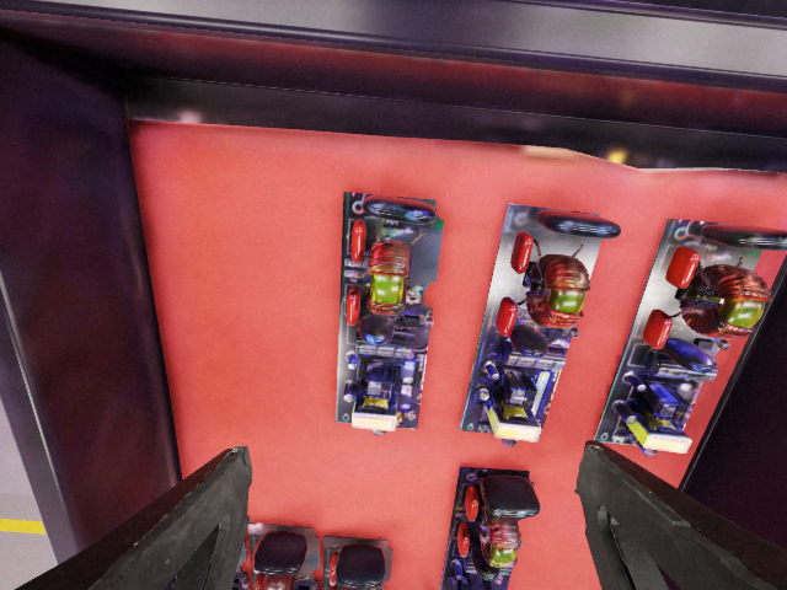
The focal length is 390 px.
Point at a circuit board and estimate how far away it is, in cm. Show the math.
Location: (676, 334)
Endpoints: (652, 455), (731, 223)
Size in pixels = √((731 - 652)² + (455 - 223)²) = 245 px
Actual size ≈ 15.6 cm
Depth = focal length · actual size / size in pixels = 390 · 15.6 / 245 = 24.8 cm
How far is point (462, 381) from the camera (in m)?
0.29
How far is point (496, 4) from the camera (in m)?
0.14
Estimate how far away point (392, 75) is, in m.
0.18
